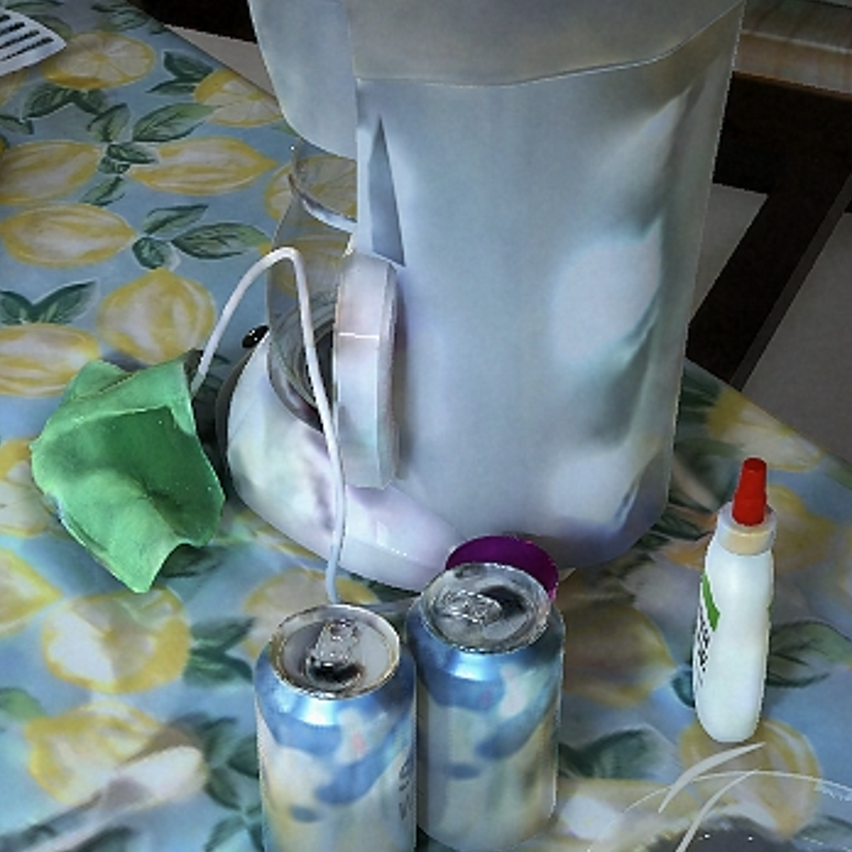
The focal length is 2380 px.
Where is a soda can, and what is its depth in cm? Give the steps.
Position in the image: (348, 806)
Edges: (257, 751), (415, 751)
Span in the image = 415 - 257 = 158 px
Real span ~ 6.5 cm
Depth = focal length * real span / span in the image = 2380 * 6.5 / 158 = 97.9 cm
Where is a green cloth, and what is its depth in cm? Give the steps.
Position in the image: (148, 463)
Edges: (39, 486), (210, 463)
Span in the image = sqrt((210 - 39)**2 + (486 - 463)**2) = 173 px
Real span ~ 9.0 cm
Depth = focal length * real span / span in the image = 2380 * 9.0 / 173 = 123.8 cm
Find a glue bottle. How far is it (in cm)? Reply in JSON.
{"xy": [733, 679], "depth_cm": 104.6}
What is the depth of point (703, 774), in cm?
106.2
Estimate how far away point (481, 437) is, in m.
1.100
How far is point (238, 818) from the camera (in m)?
1.049
